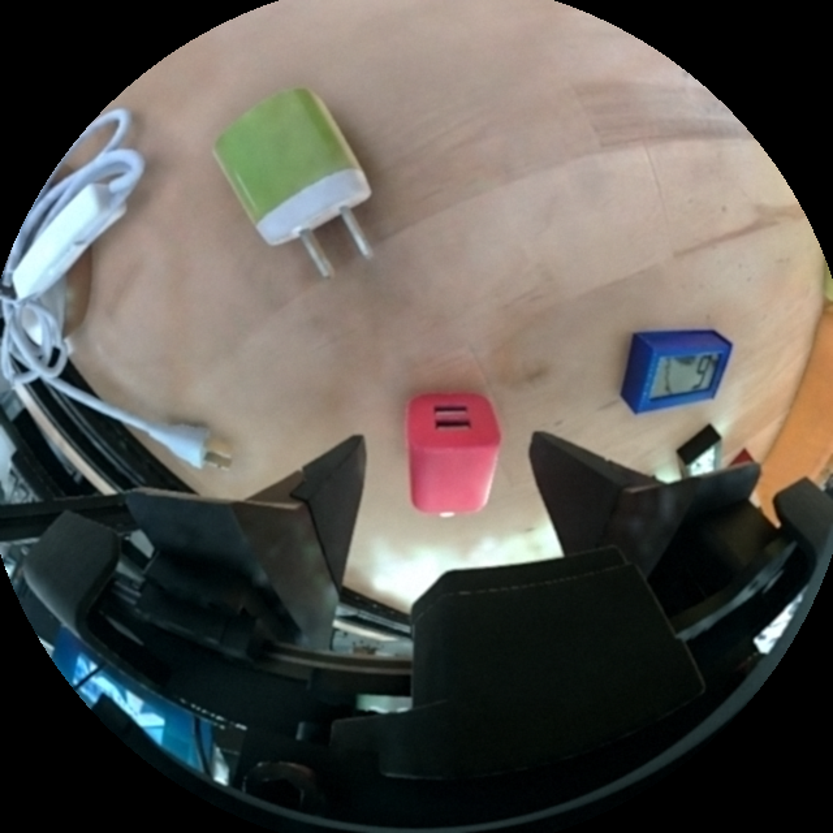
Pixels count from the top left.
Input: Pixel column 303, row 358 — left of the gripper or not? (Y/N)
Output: Y
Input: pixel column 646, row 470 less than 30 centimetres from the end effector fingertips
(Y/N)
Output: Y
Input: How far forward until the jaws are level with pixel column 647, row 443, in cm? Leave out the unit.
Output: 3.0
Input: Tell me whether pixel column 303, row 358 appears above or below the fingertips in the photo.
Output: above
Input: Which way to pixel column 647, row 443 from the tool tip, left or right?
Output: right
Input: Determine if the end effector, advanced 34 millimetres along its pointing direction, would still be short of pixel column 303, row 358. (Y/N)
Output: N
